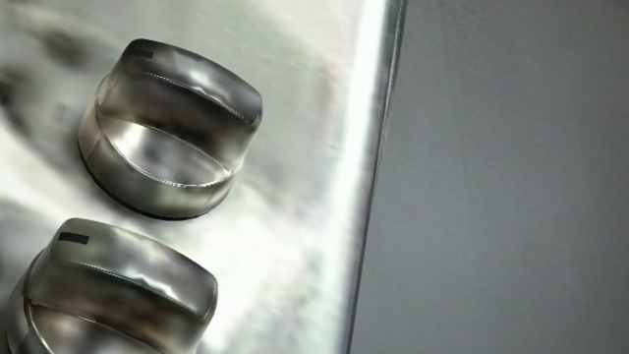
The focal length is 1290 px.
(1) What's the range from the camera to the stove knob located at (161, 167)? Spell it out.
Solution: Thirty-six centimetres
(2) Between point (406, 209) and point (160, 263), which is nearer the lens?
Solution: Point (160, 263)
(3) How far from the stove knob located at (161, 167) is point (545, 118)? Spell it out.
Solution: One hundred fifty centimetres
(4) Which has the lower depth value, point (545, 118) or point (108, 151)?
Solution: Point (108, 151)
